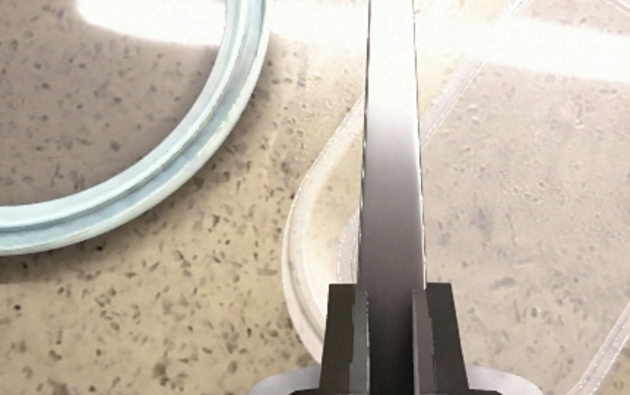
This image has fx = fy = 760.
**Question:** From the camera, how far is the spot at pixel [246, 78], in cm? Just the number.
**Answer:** 28.2

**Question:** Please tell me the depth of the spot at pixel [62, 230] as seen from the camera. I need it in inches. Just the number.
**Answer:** 10.8

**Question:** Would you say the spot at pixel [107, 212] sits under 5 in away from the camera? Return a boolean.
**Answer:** False

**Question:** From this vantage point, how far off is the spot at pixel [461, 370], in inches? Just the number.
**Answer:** 4.4

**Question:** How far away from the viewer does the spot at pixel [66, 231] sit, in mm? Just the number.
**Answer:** 273

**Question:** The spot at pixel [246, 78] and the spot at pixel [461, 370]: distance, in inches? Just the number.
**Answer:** 7.4

